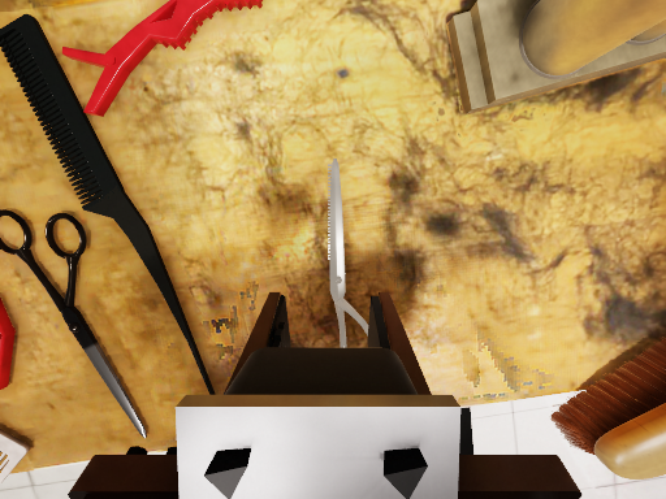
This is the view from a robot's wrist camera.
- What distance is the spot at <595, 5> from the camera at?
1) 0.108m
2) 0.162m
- 1
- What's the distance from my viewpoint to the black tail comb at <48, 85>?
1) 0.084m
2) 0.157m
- 2
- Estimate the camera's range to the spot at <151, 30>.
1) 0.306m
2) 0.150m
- 2
